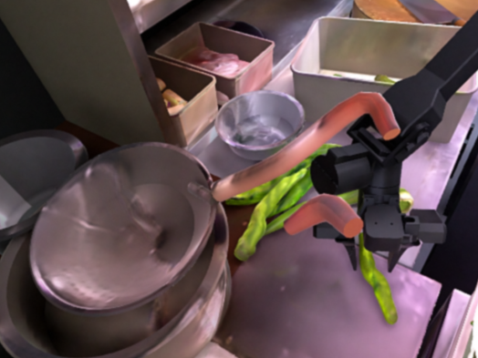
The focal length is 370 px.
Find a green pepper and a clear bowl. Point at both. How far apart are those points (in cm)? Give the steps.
Green pepper: at (388, 309), depth ≈ 55.3 cm
Clear bowl: at (237, 123), depth ≈ 85.2 cm
Gap in the image plane ≈ 40.4 cm
Depth gap = 85.2 − 55.3 = 29.9 cm
Straight-line distance = √(gap in the image plane² + depth gap²) = √(40.4² + 29.9²) = 50.3 cm
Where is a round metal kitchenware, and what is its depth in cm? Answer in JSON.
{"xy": [139, 200], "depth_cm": 59.6}
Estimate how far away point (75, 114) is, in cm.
89.5
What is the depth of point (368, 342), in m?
0.544
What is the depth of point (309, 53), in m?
0.881
